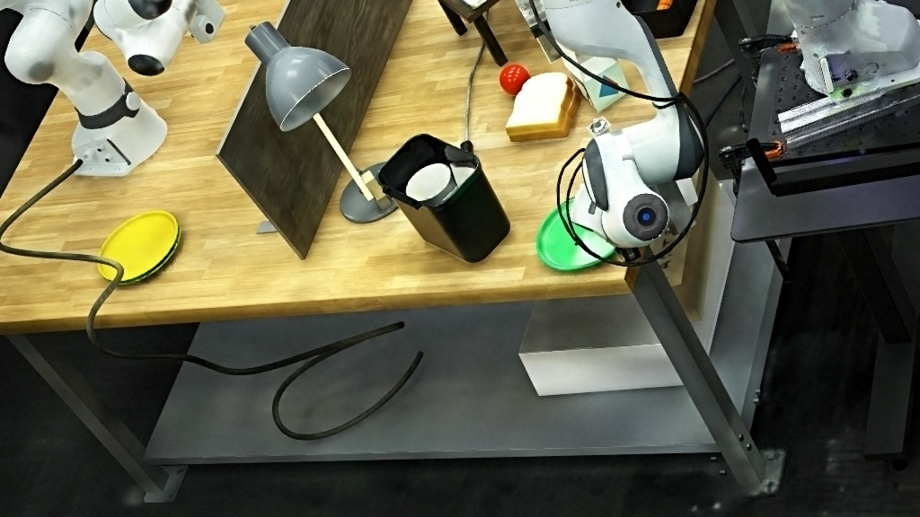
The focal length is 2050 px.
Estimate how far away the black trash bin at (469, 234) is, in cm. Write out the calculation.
Actual span ~ 24.7 cm
Edges: (403, 143), (494, 249)
Span in pixels = sqrt((494 - 403)**2 + (249 - 143)**2) = 140 px
Depth = focal length * actual span / span in pixels = 2050 * 24.7 / 140 = 361.7 cm
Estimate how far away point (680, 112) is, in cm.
307.2
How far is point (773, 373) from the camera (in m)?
4.075
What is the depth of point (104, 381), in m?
4.959
